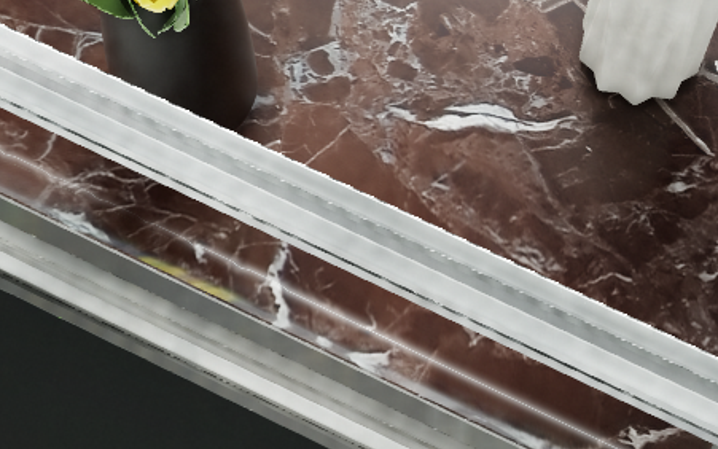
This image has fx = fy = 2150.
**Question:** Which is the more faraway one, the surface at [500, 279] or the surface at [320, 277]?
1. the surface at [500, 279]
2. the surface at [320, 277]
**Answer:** 2

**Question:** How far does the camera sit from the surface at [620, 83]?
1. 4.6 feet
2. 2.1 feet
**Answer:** 1

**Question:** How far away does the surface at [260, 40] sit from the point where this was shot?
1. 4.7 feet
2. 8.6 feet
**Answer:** 1

